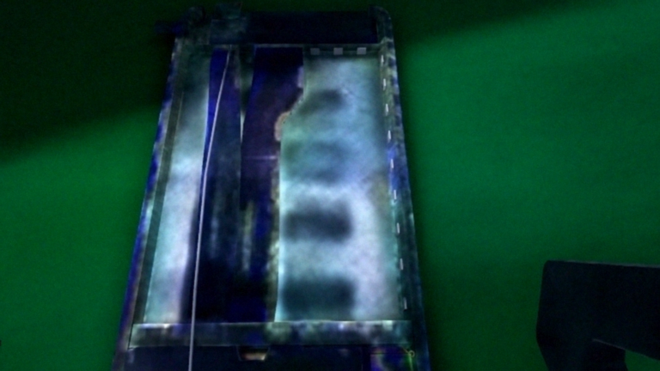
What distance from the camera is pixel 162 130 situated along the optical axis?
0.155 metres

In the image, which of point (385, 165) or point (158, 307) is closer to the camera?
point (158, 307)

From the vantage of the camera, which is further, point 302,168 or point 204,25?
point 204,25

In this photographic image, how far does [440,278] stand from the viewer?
0.457 feet

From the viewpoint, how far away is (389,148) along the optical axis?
155 millimetres

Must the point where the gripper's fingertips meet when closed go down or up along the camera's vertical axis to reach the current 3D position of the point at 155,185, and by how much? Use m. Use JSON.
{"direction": "up", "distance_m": 0.020}

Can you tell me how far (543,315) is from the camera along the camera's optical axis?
0.081 m

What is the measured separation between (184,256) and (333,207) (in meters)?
0.043

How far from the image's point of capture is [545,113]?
0.553ft

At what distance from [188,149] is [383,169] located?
2.34 inches

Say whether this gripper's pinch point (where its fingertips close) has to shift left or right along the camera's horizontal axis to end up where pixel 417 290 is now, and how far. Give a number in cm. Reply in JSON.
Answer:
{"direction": "right", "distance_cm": 3.3}

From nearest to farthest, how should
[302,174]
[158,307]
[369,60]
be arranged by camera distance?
[158,307], [302,174], [369,60]

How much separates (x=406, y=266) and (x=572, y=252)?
0.163 ft

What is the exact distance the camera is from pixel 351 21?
183 mm

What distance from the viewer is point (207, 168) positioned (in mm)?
147

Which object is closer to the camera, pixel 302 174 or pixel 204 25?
pixel 302 174

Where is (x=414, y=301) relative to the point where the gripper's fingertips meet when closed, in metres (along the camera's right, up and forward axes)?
(0.032, -0.009, 0.045)

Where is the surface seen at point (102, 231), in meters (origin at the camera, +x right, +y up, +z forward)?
(-0.065, -0.013, 0.146)

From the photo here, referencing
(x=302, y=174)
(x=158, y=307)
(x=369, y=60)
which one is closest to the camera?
(x=158, y=307)

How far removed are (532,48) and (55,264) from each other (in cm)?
17.1

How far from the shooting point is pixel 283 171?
0.151 meters

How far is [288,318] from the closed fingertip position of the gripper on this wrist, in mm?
48

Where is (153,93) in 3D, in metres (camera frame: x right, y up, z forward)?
(-0.060, 0.031, 0.172)

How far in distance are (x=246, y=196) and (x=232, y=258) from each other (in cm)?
1.9

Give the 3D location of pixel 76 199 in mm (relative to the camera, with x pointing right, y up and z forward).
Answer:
(-75, -4, 151)

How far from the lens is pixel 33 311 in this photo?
134 millimetres

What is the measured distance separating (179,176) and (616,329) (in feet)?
0.396
